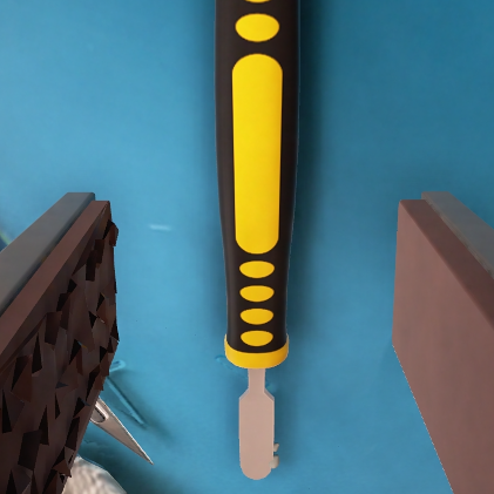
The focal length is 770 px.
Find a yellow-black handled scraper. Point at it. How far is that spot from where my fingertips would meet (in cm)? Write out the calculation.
Where the fingertips would meet: at (259, 273), depth ~ 9.6 cm
Yellow-black handled scraper: at (249, 242), depth ~ 11.3 cm
Ahead = object depth - fingertip depth = 11.3 - 9.6 = 1.7 cm
Right of the fingertips ~ -0.2 cm
Down from the fingertips ~ -0.3 cm
Distance = sqrt(ahead**2 + right**2 + down**2) = sqrt(1.7**2 + (-0.2)**2 + (-0.3)**2) = 1.7 cm
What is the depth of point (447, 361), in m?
0.071
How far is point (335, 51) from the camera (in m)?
0.104
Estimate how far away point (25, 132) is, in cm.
11.0
